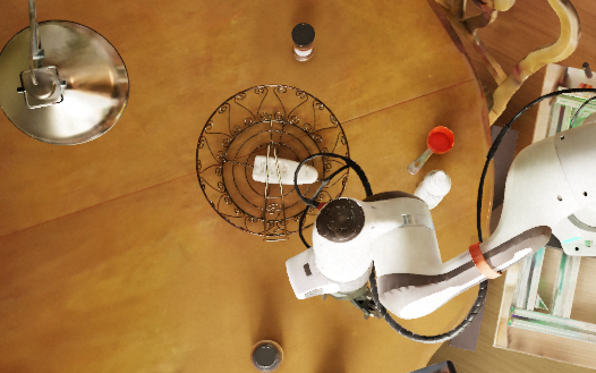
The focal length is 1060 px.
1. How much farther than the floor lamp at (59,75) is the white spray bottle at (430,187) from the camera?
1.4 feet
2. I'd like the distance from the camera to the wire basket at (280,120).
7.2 feet
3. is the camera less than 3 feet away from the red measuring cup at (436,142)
no
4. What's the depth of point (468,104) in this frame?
7.3 feet
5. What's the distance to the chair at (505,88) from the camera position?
8.1 feet
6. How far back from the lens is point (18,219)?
7.1 feet
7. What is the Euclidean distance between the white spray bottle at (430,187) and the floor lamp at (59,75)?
2.5 feet
